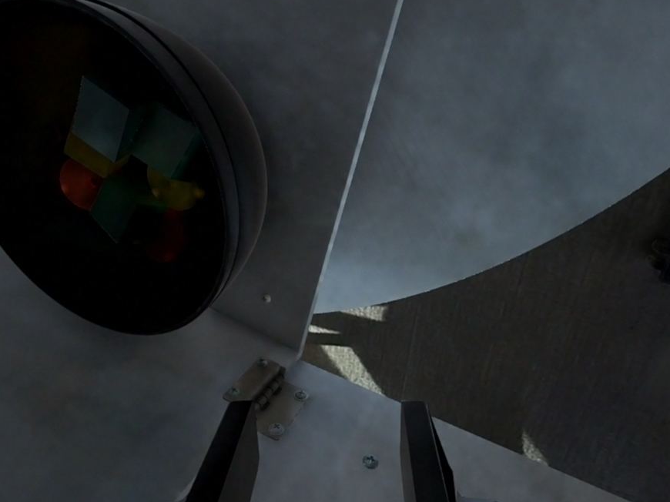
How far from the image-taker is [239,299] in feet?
1.053

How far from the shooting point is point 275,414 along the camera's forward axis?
279 mm

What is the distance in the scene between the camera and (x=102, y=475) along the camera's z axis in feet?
0.695

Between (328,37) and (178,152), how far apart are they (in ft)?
0.318

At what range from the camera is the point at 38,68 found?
253 mm

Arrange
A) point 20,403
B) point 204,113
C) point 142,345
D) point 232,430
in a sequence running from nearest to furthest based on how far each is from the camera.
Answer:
1. point 232,430
2. point 204,113
3. point 20,403
4. point 142,345

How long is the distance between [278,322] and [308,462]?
0.313ft

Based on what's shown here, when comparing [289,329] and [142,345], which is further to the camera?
[289,329]

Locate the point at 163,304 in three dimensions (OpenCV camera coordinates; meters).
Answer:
(-0.103, 0.032, 0.276)

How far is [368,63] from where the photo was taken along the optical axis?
23.2 cm

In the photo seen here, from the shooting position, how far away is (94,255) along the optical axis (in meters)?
0.296

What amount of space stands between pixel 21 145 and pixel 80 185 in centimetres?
3.7

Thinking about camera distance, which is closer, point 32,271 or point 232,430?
point 232,430

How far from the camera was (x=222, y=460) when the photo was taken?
3.70 inches

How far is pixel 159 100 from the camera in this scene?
0.808ft

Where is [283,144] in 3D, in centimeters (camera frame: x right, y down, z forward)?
(-3.0, -6.1, 26.6)

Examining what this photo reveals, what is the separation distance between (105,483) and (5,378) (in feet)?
0.284
